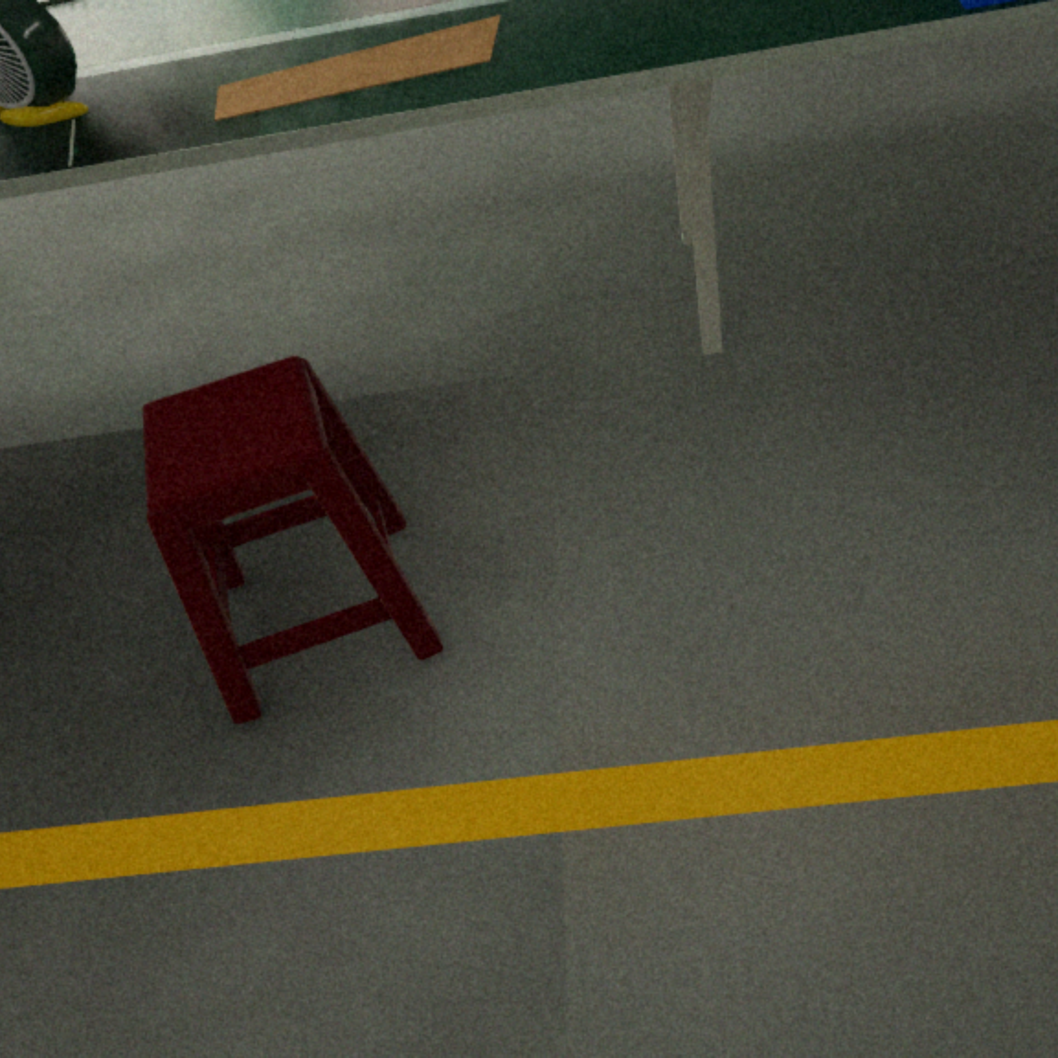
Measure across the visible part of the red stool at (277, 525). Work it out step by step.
Physical size: about 44.5 cm
Edges: (225, 378), (320, 644)
Size in the image = sqrt((320 - 225)^2 + (644 - 378)^2) = 282 px
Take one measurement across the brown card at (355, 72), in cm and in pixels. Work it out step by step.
Physical size: about 43.3 cm
Edges: (216, 107), (495, 37)
Size in the image = sqrt((495 - 216)^2 + (107 - 37)^2) = 288 px
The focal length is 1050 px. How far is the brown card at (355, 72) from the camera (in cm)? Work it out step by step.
Depth = focal length * physical size / size in the image = 1050 * 43.3 / 288 = 157.9 cm
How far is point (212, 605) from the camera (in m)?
1.581
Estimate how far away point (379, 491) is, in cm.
189.3
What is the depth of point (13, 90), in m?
1.646
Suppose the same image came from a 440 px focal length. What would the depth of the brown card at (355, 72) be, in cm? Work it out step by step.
Depth = focal length * physical size / size in the image = 440 * 43.3 / 288 = 66.2 cm
